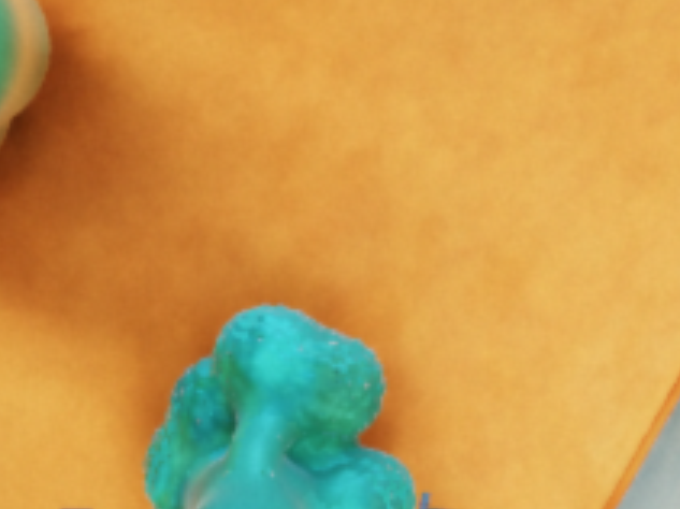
1. quick q: the spot at pixel (439, 394) under 10 centimeters from the cam?
No.
2. Does the spot at pixel (385, 297) fall at a range of less than 60 centimeters from the camera?
Yes.
3. Would you say the spot at pixel (75, 143) sits under 14 centimeters away from the camera?
No.
4. What is the distance between the camera and the spot at pixel (314, 497), in cm?
20.3
